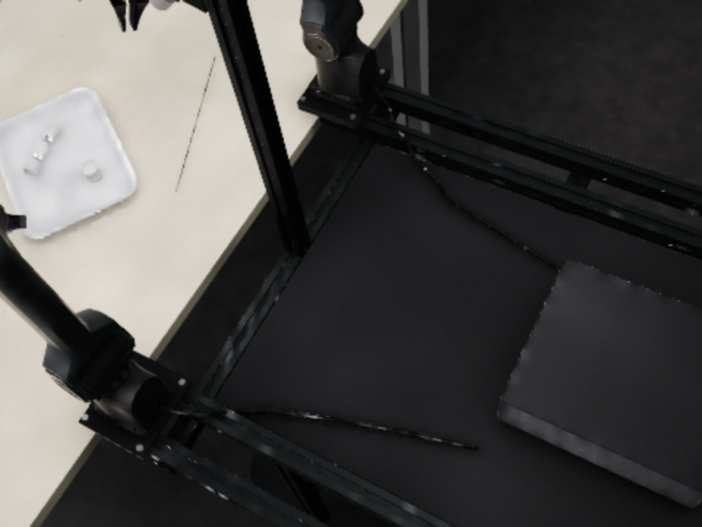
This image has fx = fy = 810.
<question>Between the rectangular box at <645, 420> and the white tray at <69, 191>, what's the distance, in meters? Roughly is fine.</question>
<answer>About 0.9m apart.</answer>
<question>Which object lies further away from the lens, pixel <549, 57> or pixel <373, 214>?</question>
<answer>Looks like pixel <549, 57>.</answer>
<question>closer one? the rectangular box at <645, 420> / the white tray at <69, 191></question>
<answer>Should be the rectangular box.</answer>
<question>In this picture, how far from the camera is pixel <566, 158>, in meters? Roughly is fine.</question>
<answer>It's about 1.3m away.</answer>
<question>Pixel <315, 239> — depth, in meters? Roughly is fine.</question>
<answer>The camera is 1.2m from pixel <315, 239>.</answer>
